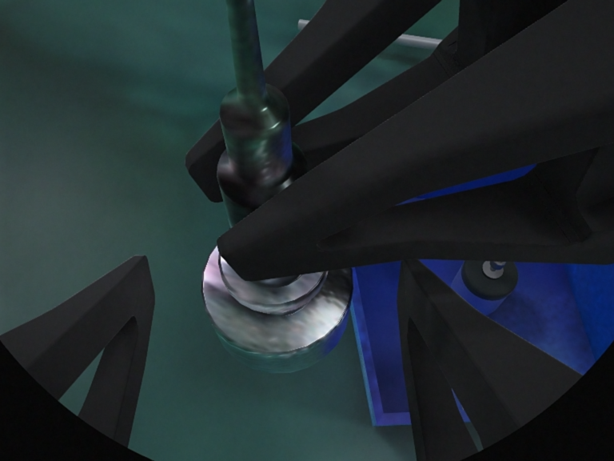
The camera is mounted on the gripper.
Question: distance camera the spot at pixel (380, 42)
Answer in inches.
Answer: It's about 3.7 inches away.

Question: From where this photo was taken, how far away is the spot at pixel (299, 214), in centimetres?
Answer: The depth is 8.5 centimetres.

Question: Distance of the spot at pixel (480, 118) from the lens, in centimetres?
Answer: About 7.4 centimetres from the camera.

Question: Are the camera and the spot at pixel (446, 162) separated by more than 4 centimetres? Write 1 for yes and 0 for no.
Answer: 1

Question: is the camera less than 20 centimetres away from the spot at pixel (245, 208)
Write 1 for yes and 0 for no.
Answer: 1

